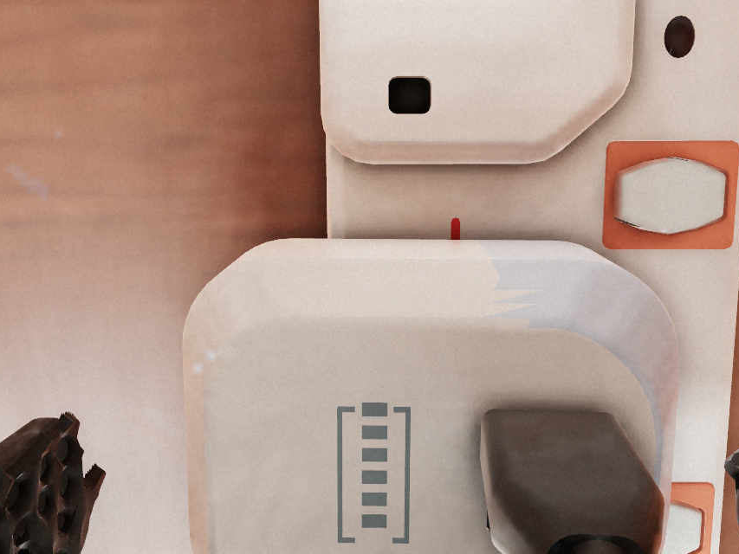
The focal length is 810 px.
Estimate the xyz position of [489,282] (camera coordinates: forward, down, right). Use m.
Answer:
(0.098, 0.001, 0.015)

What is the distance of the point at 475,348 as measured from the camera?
0.09 m

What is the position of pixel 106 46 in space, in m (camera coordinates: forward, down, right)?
(0.145, -0.041, -0.047)

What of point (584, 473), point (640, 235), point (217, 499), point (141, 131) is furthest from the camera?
point (141, 131)

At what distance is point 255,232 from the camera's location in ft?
0.49

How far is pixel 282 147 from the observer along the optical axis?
14.7cm

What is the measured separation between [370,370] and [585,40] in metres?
0.05

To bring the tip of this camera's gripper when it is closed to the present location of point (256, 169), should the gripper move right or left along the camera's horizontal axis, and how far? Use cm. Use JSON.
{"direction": "left", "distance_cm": 2.6}

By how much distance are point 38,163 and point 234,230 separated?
3.7 cm

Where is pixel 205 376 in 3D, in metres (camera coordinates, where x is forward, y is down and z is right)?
(0.095, 0.012, -0.019)

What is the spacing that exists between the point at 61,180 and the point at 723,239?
0.11m

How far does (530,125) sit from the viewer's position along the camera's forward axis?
108 mm

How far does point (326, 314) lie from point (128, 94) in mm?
75

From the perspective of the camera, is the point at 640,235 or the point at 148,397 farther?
the point at 148,397

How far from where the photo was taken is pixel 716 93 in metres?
0.12

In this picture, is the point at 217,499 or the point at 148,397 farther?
the point at 148,397

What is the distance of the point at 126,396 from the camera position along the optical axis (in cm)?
15.6

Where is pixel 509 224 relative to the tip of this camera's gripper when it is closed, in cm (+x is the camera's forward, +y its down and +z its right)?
(1.4, -3.3, 1.6)

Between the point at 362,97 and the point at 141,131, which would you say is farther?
the point at 141,131

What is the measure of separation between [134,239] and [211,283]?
0.05m

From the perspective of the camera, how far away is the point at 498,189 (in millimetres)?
122

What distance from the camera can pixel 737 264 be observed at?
123 millimetres

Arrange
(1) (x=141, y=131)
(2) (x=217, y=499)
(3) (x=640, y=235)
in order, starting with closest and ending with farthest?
(2) (x=217, y=499)
(3) (x=640, y=235)
(1) (x=141, y=131)

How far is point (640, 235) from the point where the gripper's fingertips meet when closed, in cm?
5.0

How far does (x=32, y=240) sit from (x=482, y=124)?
0.296ft

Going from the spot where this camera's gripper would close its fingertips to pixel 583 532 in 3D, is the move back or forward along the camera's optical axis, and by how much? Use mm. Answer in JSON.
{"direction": "back", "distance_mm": 44}

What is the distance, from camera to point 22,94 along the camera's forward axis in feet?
0.48
